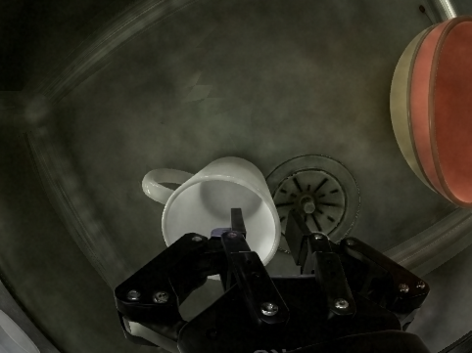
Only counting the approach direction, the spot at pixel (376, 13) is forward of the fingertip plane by 0.06 meters.
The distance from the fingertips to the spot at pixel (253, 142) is 0.09 meters.
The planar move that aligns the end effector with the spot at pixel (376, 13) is 0.13 meters to the right and 0.19 meters up.
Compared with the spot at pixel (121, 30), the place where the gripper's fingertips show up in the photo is lower.
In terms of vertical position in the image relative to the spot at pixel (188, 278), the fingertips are further up.
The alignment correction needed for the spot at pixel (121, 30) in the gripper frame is 0.13 meters to the left and 0.17 meters up.
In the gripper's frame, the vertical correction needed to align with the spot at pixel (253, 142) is 0.05 meters up.
